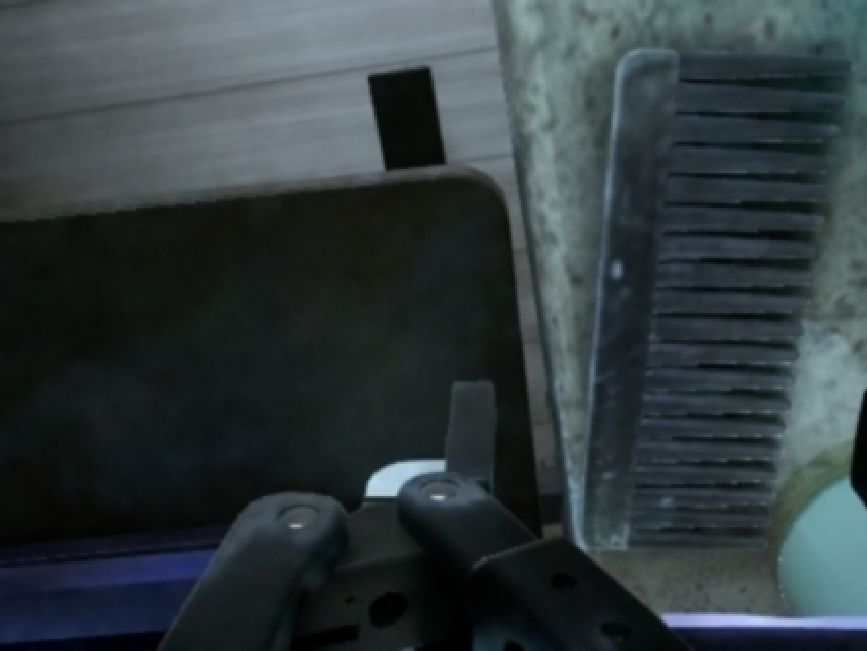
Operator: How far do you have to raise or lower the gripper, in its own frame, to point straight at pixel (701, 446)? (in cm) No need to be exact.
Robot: down: 5 cm
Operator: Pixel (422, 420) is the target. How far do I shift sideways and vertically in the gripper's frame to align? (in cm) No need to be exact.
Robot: left: 7 cm / down: 10 cm
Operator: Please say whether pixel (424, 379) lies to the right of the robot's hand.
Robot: no
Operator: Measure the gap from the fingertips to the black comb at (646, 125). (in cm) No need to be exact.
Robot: approx. 9 cm
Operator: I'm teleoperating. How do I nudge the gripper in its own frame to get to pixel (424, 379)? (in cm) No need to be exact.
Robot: left: 7 cm / down: 8 cm / forward: 19 cm
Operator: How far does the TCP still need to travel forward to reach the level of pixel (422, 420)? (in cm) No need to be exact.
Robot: approx. 19 cm
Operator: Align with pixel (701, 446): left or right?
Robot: right
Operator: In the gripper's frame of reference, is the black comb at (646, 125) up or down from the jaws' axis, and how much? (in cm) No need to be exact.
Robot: up: 5 cm
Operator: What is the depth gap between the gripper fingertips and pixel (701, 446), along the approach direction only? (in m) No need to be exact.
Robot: approx. 0.08 m
